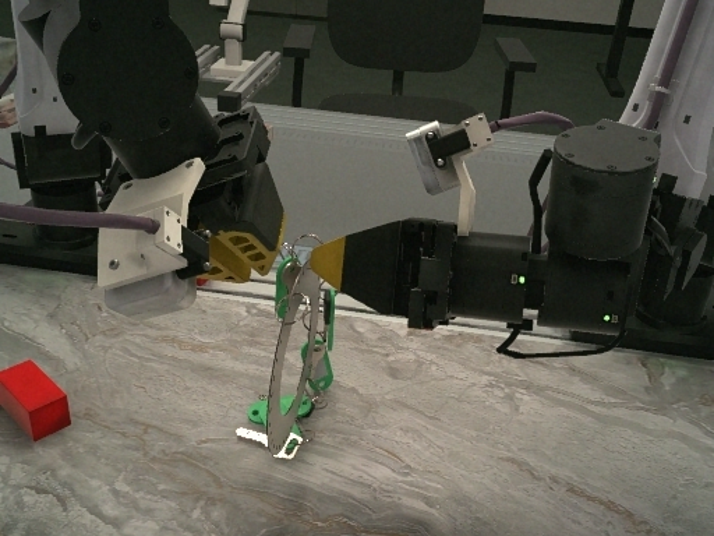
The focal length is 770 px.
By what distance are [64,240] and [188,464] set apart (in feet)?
1.055

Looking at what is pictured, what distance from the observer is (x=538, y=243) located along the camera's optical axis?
485 mm

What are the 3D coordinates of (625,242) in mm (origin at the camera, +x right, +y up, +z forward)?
(152, 15, 438)

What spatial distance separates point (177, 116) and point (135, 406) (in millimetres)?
347

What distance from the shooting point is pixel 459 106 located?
7.631 ft

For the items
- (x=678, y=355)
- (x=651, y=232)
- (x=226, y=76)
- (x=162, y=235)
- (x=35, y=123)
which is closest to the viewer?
(x=162, y=235)

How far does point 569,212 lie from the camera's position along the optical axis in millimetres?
435

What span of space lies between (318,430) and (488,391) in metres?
0.155

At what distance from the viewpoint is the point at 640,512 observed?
55.2 centimetres

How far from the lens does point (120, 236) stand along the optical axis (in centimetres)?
40.0

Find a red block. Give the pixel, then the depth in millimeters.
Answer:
(17,385), 585 millimeters

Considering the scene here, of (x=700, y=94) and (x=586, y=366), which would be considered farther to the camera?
(x=586, y=366)

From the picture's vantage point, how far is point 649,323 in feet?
2.383

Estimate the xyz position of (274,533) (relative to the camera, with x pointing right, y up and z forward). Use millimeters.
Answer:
(-55, -177, 516)

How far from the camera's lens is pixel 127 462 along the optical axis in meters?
0.564

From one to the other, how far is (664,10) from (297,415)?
1.275ft

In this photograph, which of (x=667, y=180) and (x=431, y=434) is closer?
(x=667, y=180)

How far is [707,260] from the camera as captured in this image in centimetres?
65.9
